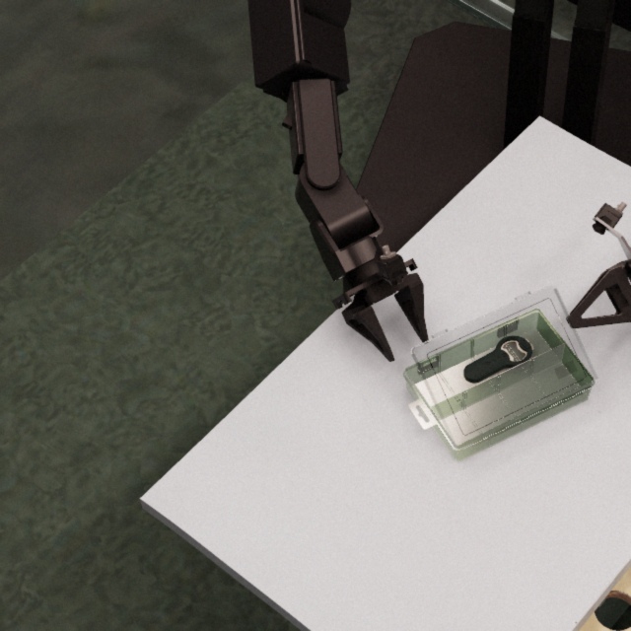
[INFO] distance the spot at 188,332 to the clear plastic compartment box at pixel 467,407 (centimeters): 105
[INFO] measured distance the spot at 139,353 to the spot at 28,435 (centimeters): 25
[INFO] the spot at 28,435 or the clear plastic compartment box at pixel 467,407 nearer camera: clear plastic compartment box at pixel 467,407
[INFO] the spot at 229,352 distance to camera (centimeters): 270
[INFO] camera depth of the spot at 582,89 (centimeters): 240
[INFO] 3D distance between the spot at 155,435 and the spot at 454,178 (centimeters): 68
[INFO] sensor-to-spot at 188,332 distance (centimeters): 273
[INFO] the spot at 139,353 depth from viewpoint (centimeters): 271
